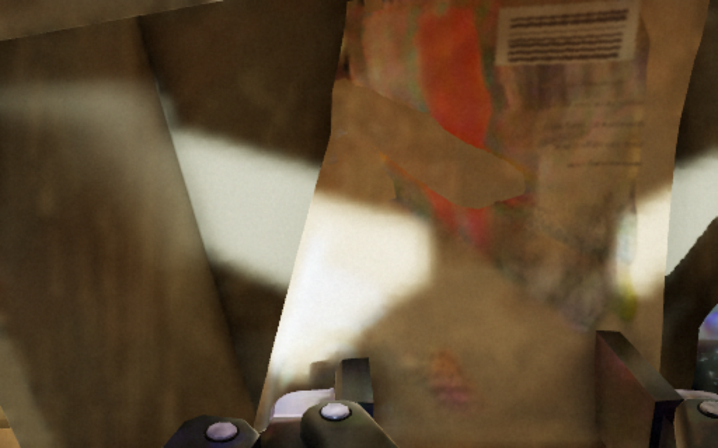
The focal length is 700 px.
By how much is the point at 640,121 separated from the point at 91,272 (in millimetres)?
122

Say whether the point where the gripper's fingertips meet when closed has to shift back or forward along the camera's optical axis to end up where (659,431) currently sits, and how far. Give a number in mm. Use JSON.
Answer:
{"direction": "back", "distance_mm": 39}

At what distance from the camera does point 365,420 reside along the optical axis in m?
0.115

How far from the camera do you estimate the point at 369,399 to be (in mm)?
128

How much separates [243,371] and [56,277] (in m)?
0.093

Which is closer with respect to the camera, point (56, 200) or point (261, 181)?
point (56, 200)

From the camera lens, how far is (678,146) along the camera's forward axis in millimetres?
168

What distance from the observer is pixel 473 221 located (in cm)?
14.9

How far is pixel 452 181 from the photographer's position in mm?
147

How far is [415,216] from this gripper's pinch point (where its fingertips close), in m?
0.044

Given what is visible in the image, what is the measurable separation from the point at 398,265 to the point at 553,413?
5.0 cm

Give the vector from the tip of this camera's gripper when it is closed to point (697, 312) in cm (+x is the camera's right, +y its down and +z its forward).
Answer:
(6.3, -0.9, 1.7)

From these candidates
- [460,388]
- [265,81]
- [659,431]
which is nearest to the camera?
[659,431]

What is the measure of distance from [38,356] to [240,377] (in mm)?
95

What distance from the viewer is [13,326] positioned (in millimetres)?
117

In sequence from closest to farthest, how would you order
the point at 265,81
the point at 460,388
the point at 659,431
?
the point at 659,431
the point at 460,388
the point at 265,81

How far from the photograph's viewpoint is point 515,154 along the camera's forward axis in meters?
0.151

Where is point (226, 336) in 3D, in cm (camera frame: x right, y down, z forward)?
(-3.9, 3.3, 20.5)

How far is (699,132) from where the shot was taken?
16.6cm

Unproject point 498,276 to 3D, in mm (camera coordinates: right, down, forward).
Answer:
(30, 11, 152)

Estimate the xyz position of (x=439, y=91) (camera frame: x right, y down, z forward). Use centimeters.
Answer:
(1.7, -2.8, 14.5)

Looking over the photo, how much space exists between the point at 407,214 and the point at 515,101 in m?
0.034

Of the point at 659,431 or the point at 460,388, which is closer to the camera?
the point at 659,431

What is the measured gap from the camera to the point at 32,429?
0.404 ft

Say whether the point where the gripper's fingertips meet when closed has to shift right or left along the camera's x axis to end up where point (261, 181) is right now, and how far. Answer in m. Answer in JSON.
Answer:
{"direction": "left", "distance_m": 0.053}

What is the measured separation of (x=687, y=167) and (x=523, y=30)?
2.24 inches

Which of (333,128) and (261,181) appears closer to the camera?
(333,128)
